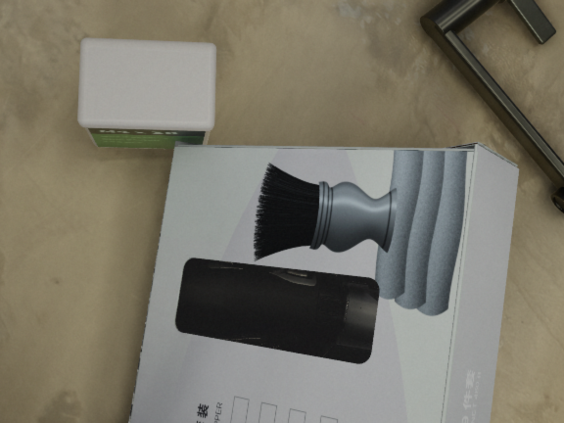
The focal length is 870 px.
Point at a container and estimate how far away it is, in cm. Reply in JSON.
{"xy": [123, 97], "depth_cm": 54.0}
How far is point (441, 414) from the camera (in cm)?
44.7
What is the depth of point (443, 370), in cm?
45.1
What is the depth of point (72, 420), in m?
0.619
